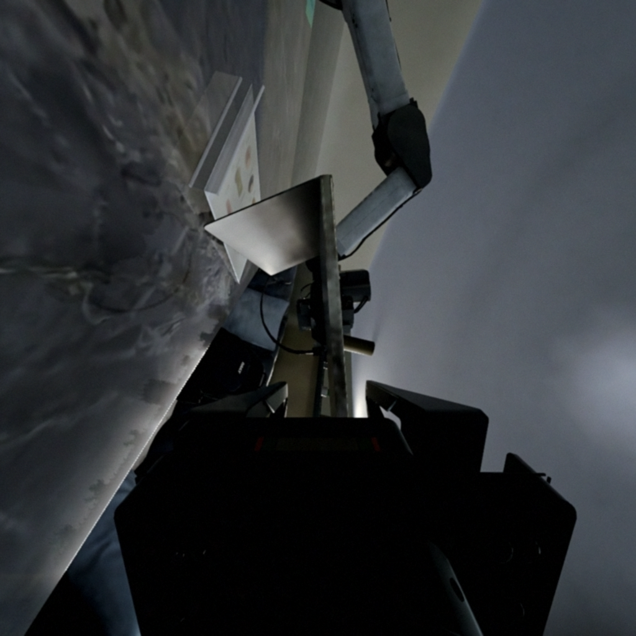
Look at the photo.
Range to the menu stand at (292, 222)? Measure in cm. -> About 20.4 centimeters.
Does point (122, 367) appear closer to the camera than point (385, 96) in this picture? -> Yes.
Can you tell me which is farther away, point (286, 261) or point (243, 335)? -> Point (243, 335).
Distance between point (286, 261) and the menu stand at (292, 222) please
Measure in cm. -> About 12.8 centimeters.
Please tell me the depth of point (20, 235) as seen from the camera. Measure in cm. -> About 13.7 centimeters.
